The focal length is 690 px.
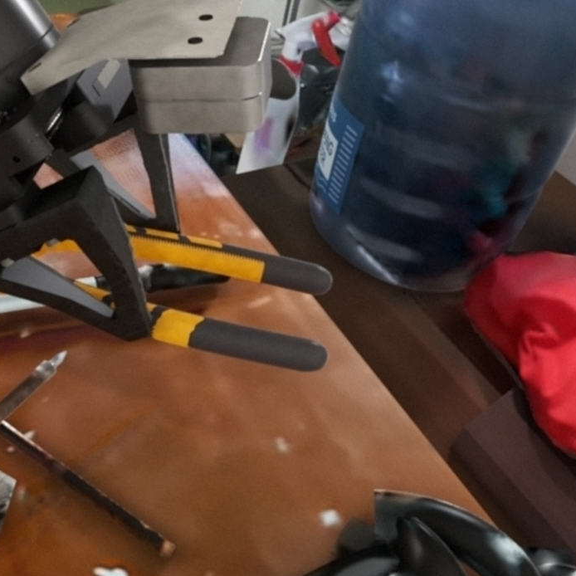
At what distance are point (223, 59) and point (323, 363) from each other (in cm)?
13.3

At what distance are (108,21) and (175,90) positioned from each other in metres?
0.046

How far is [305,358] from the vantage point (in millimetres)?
285

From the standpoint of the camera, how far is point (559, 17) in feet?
2.087

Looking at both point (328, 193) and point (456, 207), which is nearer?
point (456, 207)

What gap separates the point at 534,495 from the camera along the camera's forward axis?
658mm

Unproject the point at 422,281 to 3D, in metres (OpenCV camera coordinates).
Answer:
(0.165, -0.008, 0.863)

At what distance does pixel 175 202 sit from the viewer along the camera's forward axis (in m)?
0.319

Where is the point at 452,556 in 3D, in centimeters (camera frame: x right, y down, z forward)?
(7.0, 11.5, 30.4)

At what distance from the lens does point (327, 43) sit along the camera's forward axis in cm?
92.0

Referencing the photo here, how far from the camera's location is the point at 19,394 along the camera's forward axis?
30.6 centimetres

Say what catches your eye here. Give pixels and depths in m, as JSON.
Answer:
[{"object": "blue water jug", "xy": [447, 30], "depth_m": 0.658}, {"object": "dark thin stick", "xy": [16, 436], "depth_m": 0.332}]

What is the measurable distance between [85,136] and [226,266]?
0.101 meters

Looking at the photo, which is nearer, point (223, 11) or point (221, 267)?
point (223, 11)

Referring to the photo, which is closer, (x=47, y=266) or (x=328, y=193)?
(x=47, y=266)

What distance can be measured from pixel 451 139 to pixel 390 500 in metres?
0.490

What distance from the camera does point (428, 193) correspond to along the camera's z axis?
0.779m

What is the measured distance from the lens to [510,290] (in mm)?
827
